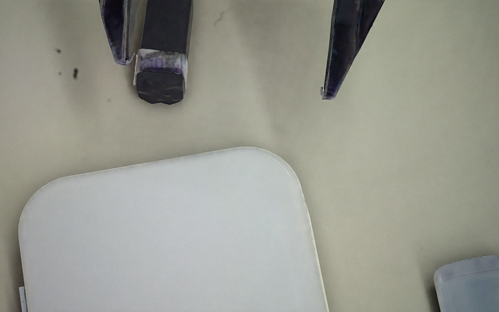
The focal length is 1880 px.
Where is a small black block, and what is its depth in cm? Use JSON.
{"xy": [160, 27], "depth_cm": 62.1}
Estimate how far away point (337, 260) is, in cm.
60.3
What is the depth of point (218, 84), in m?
0.630
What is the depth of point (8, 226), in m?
0.610
